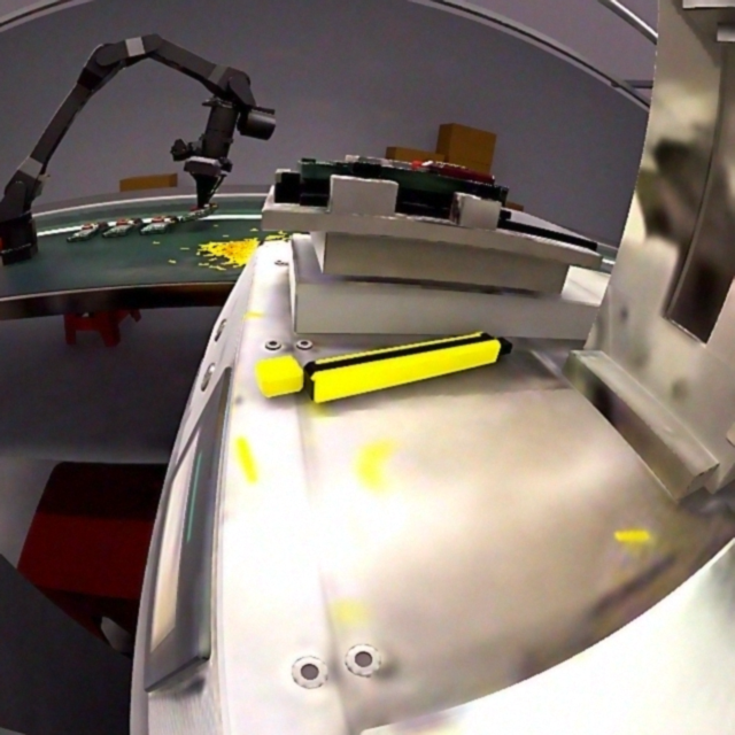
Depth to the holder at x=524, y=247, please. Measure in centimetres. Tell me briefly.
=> It's 17.2 centimetres away.
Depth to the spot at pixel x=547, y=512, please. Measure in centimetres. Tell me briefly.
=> It's 11.1 centimetres away.
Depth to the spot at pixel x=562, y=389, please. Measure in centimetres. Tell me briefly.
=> It's 18.1 centimetres away.
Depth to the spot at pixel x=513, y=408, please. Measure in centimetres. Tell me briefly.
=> It's 16.2 centimetres away.
